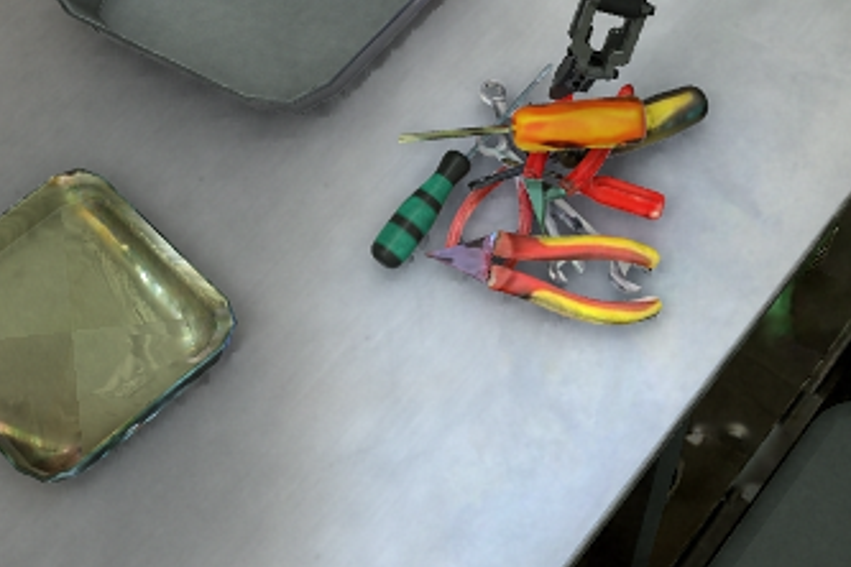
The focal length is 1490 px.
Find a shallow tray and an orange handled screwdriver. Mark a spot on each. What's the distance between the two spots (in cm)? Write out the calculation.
Shallow tray: pixel (37, 369), depth ~ 102.8 cm
Orange handled screwdriver: pixel (601, 116), depth ~ 99.8 cm
Difference across the image ~ 42.2 cm
Depth difference = 102.8 - 99.8 = 3.0 cm
Straight-line distance = sqrt(difference across the image**2 + depth difference**2) = sqrt(42.2**2 + 3.0**2) = 42.3 cm
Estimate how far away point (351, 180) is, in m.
1.089
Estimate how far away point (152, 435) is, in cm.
99.9
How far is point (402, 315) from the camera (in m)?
1.028
